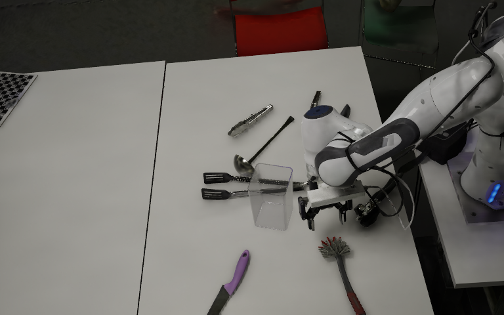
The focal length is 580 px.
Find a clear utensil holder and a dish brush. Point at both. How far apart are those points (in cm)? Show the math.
Clear utensil holder: at (266, 203), depth ≈ 156.8 cm
Dish brush: at (351, 294), depth ≈ 148.3 cm
Gap across the image ≈ 31.2 cm
Depth gap = 156.8 − 148.3 = 8.5 cm
Distance = √(gap across the image² + depth gap²) = √(31.2² + 8.5²) = 32.3 cm
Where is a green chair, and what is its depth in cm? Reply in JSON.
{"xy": [380, 14], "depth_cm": 279.9}
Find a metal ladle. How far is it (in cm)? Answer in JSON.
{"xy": [239, 163], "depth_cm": 174.2}
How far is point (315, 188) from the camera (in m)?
1.422
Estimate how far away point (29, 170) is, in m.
1.905
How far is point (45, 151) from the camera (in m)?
1.961
